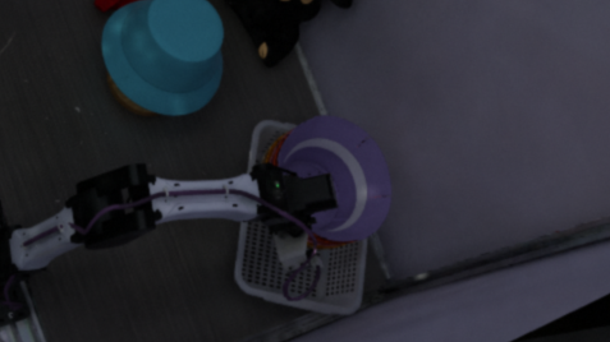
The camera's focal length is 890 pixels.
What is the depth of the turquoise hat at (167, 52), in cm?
160.8
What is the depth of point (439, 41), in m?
1.577
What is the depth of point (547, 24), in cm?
136.3
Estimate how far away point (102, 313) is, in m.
1.591
